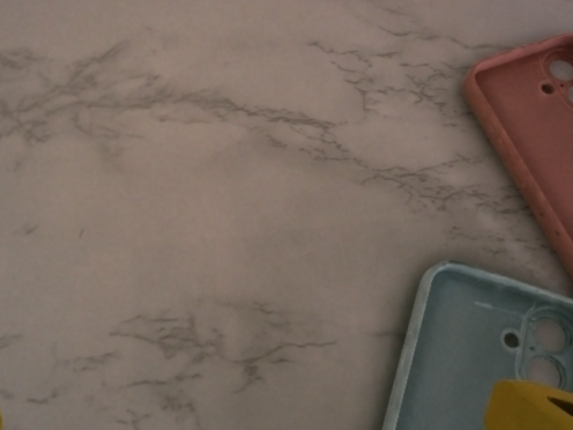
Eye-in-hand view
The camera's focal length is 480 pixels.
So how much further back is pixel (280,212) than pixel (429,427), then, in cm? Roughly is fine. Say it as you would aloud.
Three centimetres
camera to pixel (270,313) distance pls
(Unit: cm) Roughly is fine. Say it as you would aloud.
Twenty-two centimetres
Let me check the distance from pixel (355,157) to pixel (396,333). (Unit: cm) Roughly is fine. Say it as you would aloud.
Nine centimetres
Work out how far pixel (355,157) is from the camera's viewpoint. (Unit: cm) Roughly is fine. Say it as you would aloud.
Twenty-five centimetres
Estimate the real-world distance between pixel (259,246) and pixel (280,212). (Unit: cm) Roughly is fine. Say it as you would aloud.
Two centimetres
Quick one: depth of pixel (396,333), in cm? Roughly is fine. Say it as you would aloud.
Twenty-two centimetres
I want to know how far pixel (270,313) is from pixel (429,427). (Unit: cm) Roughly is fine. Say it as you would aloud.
Eight centimetres
